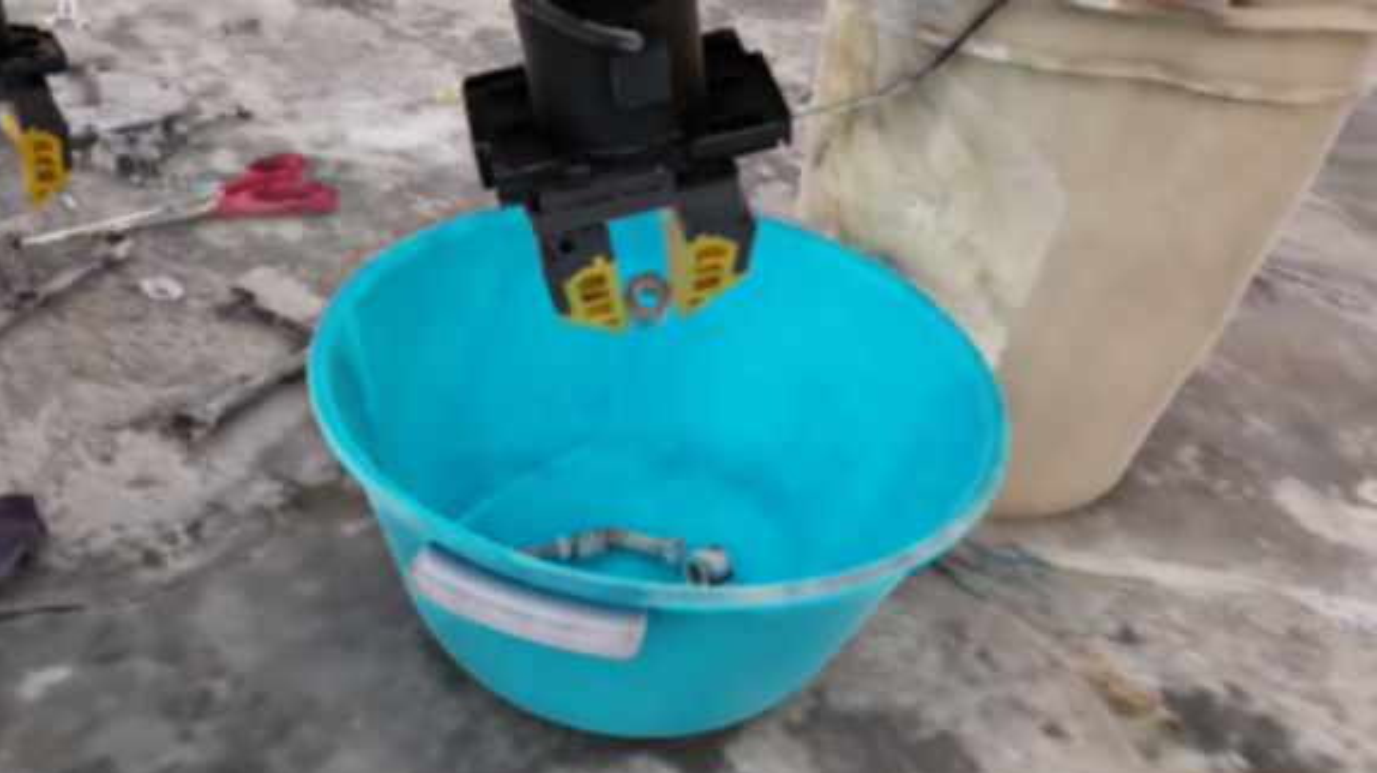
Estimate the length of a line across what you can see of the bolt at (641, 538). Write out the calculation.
True span ≈ 4.1 cm
Edge pixels: (607, 525), (681, 553)
Apparent span = √((681 − 607)² + (553 − 525)²) = 79 px
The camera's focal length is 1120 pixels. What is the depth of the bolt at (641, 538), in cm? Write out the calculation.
Depth = focal length × true span ÷ apparent span = 1120 × 4.1 ÷ 79 = 58.1 cm
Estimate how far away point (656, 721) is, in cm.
45.0
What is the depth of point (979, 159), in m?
0.50
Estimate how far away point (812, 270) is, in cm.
56.3
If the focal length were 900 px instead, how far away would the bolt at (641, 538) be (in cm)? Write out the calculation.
Depth = focal length × true span ÷ apparent span = 900 × 4.1 ÷ 79 = 46.7 cm
